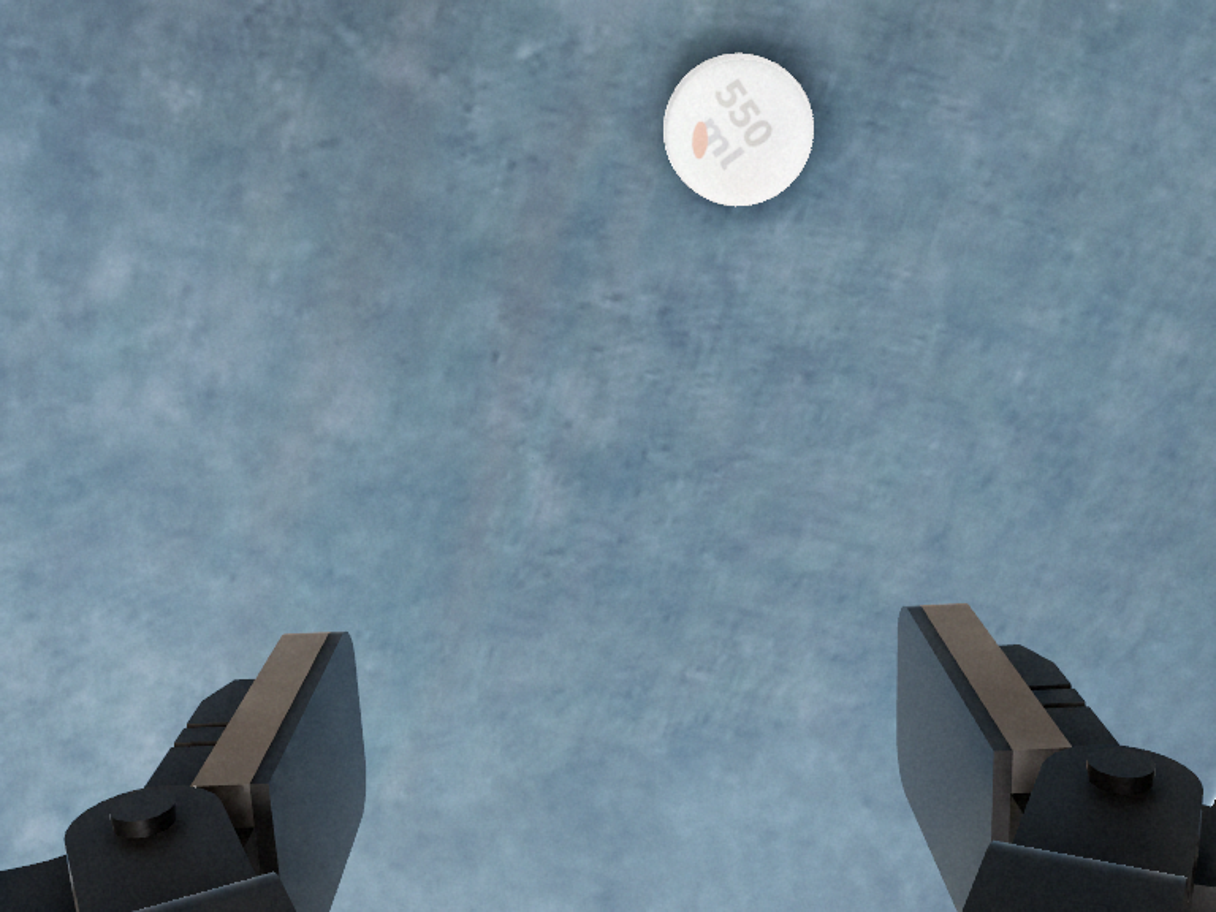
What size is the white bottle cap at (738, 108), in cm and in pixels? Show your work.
Real size ≈ 3.2 cm
Endpoints: (738, 53), (738, 205)
Apparent size = 205 − 53 = 152 px
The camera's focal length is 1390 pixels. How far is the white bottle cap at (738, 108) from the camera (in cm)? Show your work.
Distance from the camera = focal length × real size ÷ apparent size = 1390 × 3.2 ÷ 152 = 29.3 cm
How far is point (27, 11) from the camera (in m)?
0.304
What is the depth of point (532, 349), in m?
0.324
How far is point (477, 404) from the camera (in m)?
0.328
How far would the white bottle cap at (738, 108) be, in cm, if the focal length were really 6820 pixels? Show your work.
Distance from the camera = focal length × real size ÷ apparent size = 6820 × 3.2 ÷ 152 = 143.6 cm
